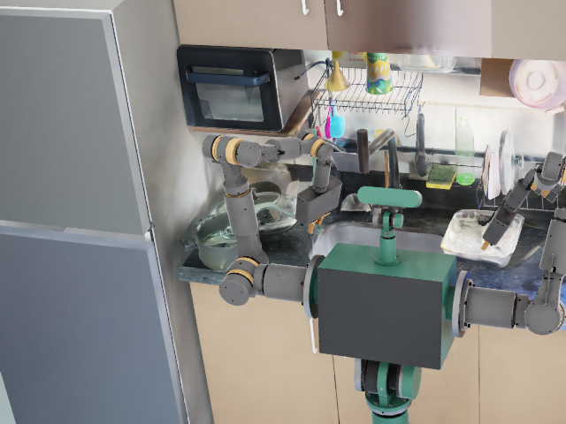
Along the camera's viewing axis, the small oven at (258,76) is 3.17 meters out.
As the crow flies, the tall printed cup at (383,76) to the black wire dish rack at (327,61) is 0.21 meters.
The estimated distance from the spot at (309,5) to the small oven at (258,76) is 0.25 meters.
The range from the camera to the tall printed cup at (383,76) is 3.27 meters.
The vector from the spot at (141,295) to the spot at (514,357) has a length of 1.12 meters.
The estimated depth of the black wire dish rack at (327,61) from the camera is 3.40 meters.
